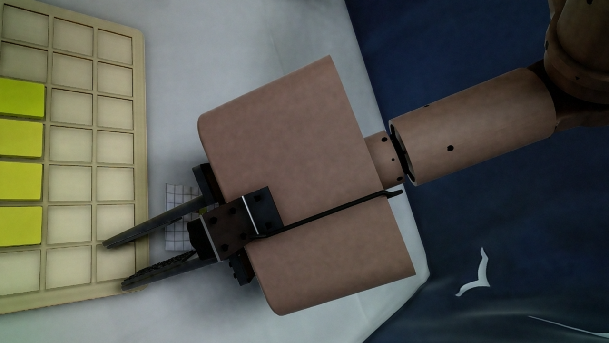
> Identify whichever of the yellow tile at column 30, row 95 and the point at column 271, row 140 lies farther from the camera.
Probably the yellow tile at column 30, row 95.
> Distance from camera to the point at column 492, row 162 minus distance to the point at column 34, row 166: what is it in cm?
My estimate is 20.9 cm.
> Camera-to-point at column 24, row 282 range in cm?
Maybe 22.9 cm.
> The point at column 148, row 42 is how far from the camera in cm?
About 32.7 cm.
